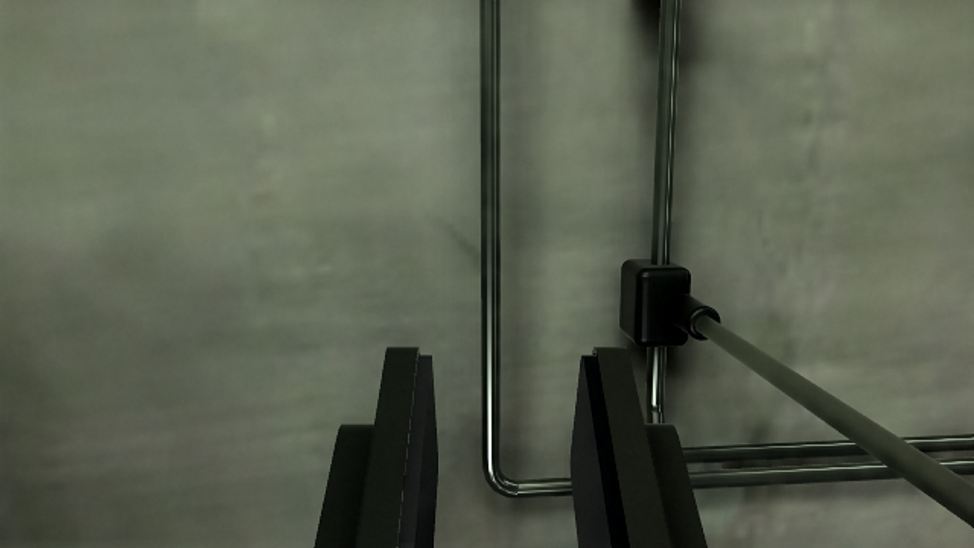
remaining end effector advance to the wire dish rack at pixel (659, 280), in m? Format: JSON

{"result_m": 0.024}

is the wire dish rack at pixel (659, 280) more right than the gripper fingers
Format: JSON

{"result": true}

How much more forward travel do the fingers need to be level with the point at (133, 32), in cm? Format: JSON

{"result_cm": 5.2}

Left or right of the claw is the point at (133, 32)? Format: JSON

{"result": "left"}

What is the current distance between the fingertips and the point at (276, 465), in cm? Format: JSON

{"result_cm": 6.1}

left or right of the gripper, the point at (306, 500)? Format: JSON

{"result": "left"}

